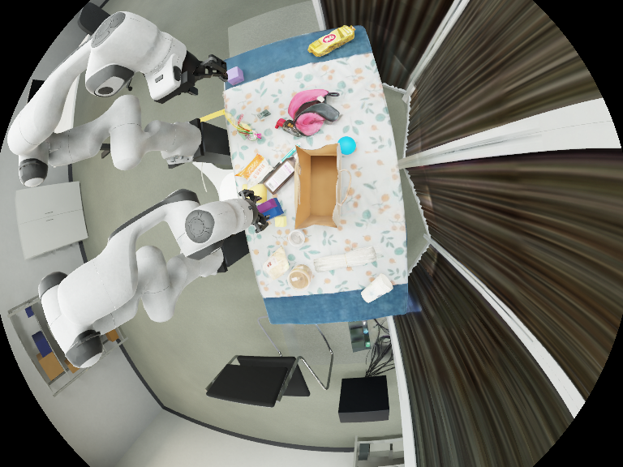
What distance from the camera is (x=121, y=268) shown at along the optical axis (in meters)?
0.300

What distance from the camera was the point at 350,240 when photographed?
0.780m

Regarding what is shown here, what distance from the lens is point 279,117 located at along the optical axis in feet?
2.372

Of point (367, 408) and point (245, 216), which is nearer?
point (245, 216)

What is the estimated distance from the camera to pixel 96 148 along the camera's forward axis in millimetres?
402

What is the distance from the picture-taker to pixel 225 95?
73.3 centimetres

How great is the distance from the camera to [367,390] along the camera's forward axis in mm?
1597

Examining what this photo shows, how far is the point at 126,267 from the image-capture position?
1.024 ft

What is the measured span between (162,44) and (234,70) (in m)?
0.539

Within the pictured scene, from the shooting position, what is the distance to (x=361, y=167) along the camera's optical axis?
2.350 ft

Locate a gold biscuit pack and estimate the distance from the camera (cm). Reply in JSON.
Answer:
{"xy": [330, 40], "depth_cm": 57.8}

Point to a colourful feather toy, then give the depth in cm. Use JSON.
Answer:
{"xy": [238, 125], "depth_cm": 60.5}

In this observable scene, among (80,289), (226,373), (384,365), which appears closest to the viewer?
(80,289)

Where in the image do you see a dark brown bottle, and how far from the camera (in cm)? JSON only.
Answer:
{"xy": [280, 177], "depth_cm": 73.4}

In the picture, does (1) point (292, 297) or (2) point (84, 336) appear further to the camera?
(1) point (292, 297)

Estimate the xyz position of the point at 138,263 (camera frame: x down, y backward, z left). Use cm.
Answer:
(8.6, -48.9, 48.9)

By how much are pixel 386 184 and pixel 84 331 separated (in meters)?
0.915

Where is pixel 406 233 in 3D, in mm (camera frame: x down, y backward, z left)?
(-1, -737, -335)

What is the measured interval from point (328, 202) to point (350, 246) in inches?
6.92

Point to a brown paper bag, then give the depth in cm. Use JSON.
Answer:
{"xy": [319, 179], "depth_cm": 75.0}

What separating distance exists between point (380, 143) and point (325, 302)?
2.064ft
